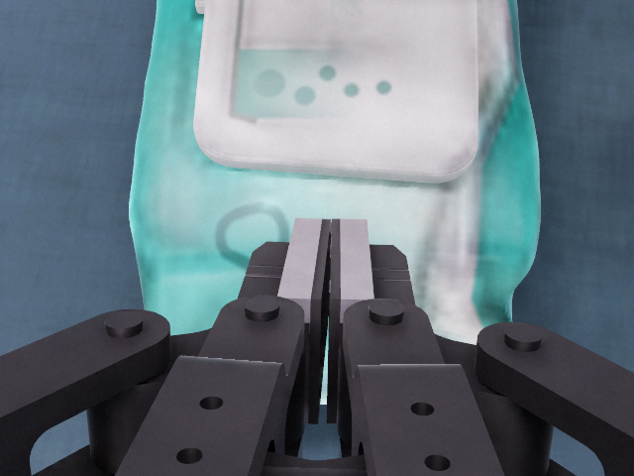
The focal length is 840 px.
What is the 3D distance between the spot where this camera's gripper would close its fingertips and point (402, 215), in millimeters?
39

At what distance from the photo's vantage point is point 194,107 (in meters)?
0.20

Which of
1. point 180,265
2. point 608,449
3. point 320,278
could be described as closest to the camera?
point 608,449

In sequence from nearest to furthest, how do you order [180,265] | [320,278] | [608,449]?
[608,449] < [320,278] < [180,265]

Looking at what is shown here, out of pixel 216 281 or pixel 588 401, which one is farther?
pixel 216 281

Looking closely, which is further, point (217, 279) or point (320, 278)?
point (217, 279)

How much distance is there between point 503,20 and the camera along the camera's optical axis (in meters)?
0.21

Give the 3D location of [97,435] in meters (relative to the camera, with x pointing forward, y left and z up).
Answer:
(0.113, 0.029, -0.027)

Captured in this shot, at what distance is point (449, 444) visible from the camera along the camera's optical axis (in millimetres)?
82

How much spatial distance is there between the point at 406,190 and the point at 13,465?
115 millimetres

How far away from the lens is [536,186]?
0.646ft

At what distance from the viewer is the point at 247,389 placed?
0.09m

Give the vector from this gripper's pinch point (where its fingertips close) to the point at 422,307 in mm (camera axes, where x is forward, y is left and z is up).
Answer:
(39, -22, -8)

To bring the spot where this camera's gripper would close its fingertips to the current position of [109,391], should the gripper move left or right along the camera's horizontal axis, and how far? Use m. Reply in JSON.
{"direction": "left", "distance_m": 0.028}

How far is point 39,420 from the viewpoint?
98mm

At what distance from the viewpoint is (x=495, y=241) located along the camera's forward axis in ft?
0.62

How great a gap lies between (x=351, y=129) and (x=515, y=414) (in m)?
0.10

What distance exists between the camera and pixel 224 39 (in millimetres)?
199

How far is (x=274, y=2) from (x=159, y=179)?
52 mm

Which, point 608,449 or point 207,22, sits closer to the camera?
point 608,449

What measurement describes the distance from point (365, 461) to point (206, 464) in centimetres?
2.0

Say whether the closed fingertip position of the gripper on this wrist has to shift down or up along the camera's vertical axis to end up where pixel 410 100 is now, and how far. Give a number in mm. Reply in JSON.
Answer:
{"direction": "up", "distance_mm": 39}

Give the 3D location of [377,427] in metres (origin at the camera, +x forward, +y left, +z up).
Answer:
(0.085, -0.006, -0.019)

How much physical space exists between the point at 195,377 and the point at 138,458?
1.5cm

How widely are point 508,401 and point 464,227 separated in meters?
0.09

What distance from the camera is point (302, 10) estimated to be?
0.20m

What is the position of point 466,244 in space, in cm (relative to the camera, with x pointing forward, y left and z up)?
(18.9, -3.4, -0.1)
